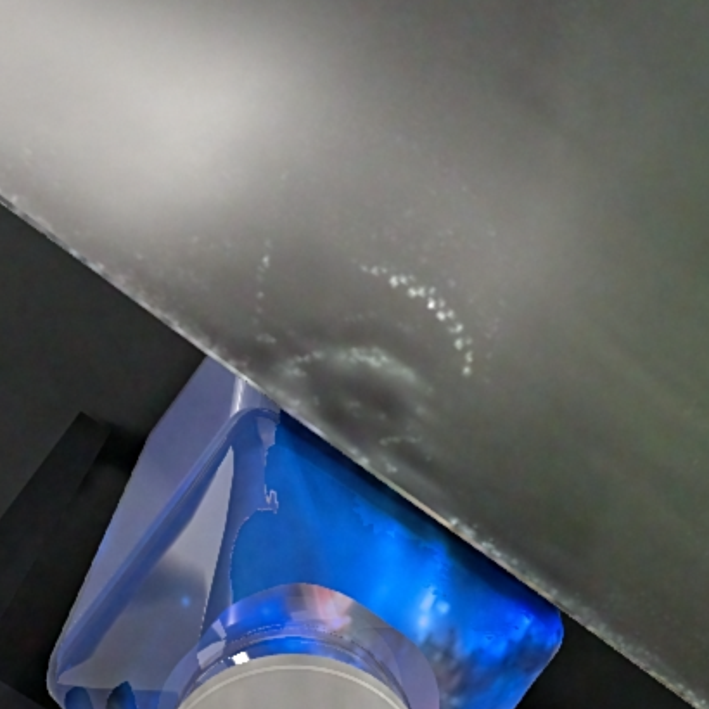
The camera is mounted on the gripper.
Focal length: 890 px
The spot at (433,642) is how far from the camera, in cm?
Approximately 15.2 centimeters.
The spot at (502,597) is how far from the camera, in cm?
Approximately 16.0 centimeters.
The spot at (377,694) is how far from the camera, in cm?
Approximately 12.8 centimeters.
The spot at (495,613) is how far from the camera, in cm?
Approximately 15.8 centimeters.
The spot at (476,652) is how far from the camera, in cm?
Approximately 15.4 centimeters.
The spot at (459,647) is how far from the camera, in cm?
Approximately 15.3 centimeters.
